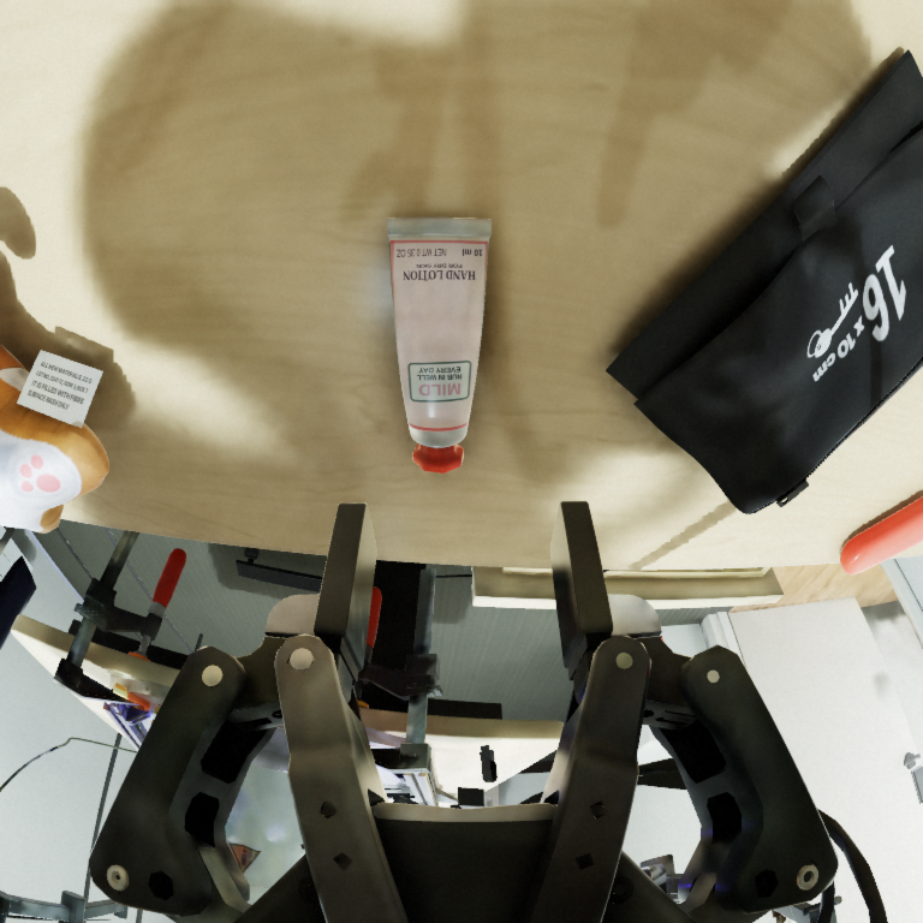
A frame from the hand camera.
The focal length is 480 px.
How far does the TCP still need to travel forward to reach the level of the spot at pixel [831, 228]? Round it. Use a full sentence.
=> The gripper's remaining advance to be level with the spot at pixel [831, 228] is 2 inches.
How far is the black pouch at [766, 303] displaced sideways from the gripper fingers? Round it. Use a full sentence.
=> Seen from the wrist camera, the black pouch at [766, 303] is offset from the fingertips by 4 inches to the right.
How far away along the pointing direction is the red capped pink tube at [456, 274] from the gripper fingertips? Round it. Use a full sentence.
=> Counting only the direction the gripper points, the red capped pink tube at [456, 274] is ahead of the jaw tips by 2 inches.
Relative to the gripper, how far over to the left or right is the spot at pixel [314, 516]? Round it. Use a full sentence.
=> The horizontal offset in the image from the tool tip to the spot at pixel [314, 516] is 3 inches to the left.
